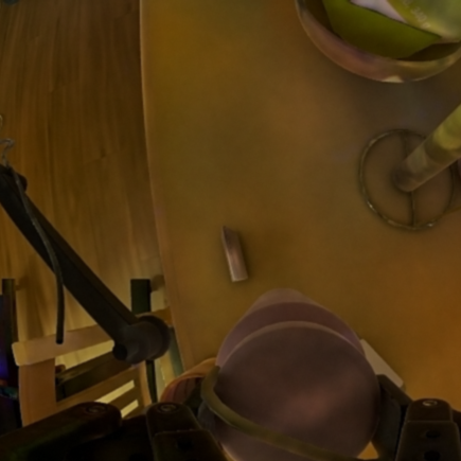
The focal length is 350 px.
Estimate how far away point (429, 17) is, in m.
0.37
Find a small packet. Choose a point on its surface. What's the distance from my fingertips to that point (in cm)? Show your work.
Where the fingertips would meet: at (294, 397), depth ≈ 13.2 cm
Small packet: at (236, 268), depth ≈ 43.3 cm
Ahead = object depth − fingertip depth = 43.3 − 13.2 = 30.1 cm
Right of the fingertips ≈ -5.6 cm
Down from the fingertips ≈ -3.9 cm
Straight-line distance = √(ahead² + right² + down²) = √(30.1² + (-5.6)² + (-3.9)²) = 30.9 cm
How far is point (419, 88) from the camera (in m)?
0.51
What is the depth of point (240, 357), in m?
0.11
